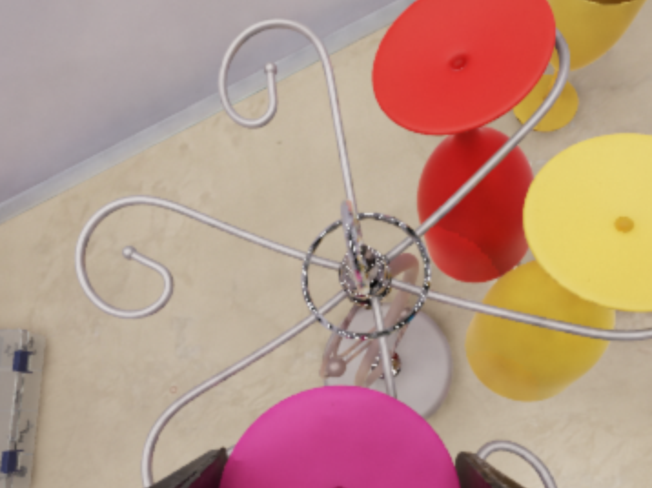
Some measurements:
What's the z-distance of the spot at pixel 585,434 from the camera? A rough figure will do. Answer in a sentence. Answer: I'd say 0.42 m.
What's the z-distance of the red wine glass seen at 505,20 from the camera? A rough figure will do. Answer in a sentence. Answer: I'd say 0.21 m.
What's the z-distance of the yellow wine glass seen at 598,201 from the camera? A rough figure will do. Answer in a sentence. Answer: I'd say 0.18 m.
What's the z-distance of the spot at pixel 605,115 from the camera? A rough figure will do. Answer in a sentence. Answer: I'd say 0.56 m.
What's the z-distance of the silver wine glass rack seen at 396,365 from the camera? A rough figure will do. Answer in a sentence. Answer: I'd say 0.46 m.
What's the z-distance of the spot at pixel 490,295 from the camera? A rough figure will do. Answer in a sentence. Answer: I'd say 0.26 m.
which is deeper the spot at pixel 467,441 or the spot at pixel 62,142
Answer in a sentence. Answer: The spot at pixel 62,142 is deeper.
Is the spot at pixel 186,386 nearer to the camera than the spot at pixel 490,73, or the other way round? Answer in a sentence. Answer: That's the spot at pixel 490,73.
